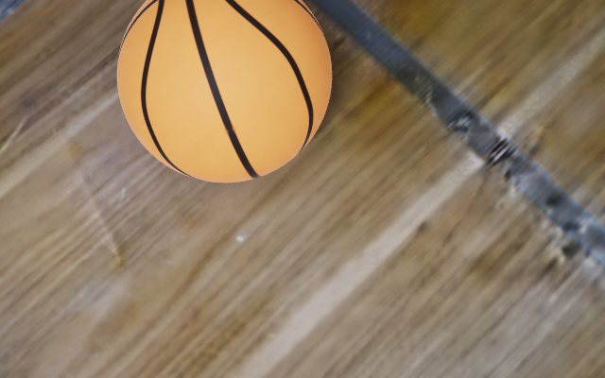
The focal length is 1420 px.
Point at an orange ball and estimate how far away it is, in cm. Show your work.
Pixel: (183, 84)
Edge pixels: (118, 91), (330, 91)
Size in the image = 330 - 118 = 212 px
Real size ≈ 11.1 cm
Distance = focal length × real size / size in the image = 1420 × 11.1 / 212 = 74.3 cm
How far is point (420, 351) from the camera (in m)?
0.782
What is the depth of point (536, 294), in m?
0.796
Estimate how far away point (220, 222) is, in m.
0.800
